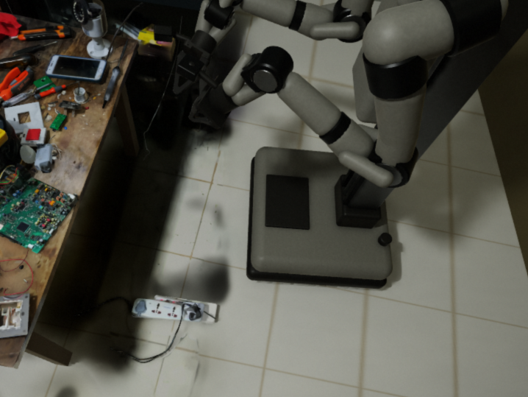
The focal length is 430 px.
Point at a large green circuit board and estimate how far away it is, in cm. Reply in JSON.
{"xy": [23, 213], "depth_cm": 102.4}
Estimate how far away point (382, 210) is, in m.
1.50
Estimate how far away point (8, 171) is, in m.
1.02
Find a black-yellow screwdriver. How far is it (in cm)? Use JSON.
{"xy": [22, 60], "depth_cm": 118.4}
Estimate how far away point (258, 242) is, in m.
1.41
